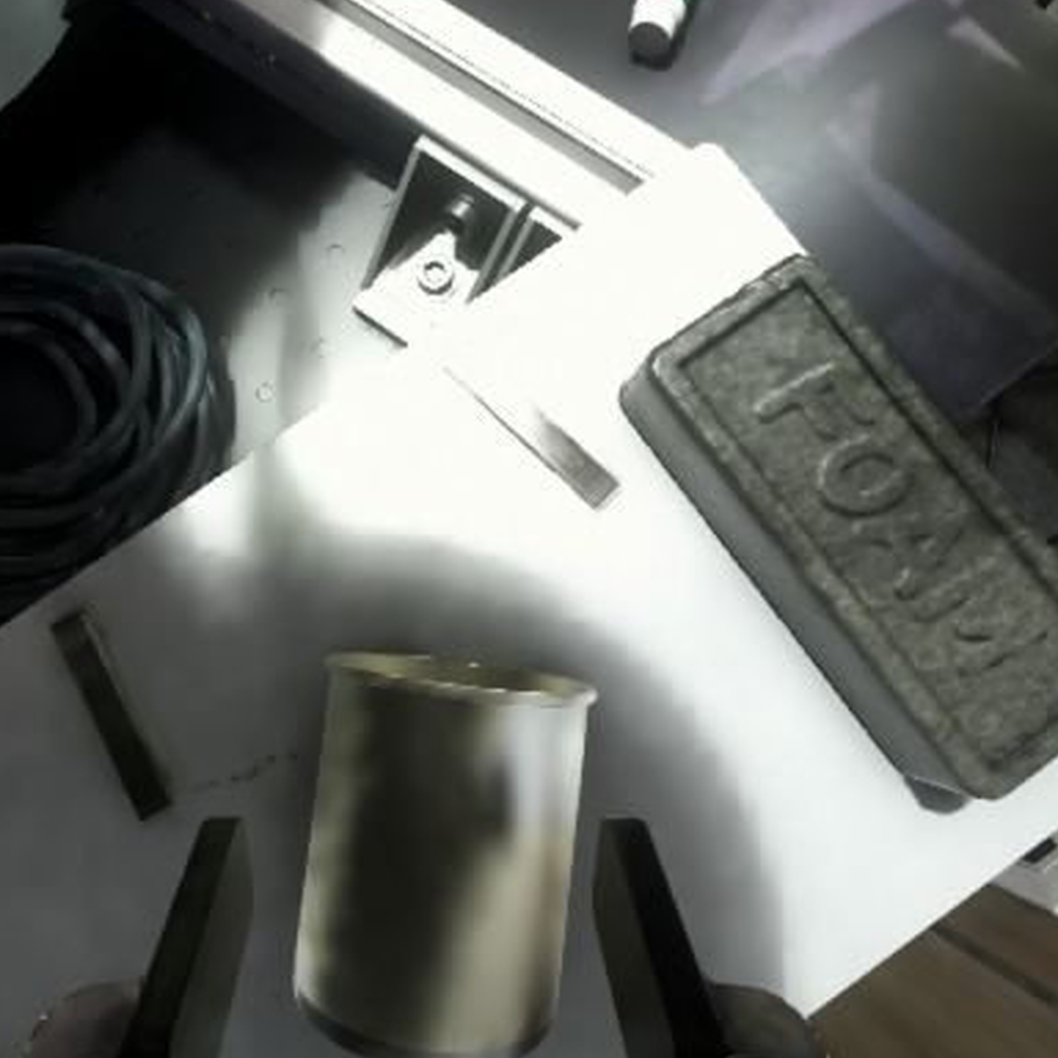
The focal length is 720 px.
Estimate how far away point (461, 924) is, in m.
0.13
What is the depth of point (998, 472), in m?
1.05
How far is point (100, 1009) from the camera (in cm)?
8.9
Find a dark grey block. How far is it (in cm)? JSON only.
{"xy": [918, 640], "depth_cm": 16.3}
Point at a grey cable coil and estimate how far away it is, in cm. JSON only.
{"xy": [31, 285], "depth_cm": 25.3}
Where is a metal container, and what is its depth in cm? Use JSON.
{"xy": [447, 847], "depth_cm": 13.1}
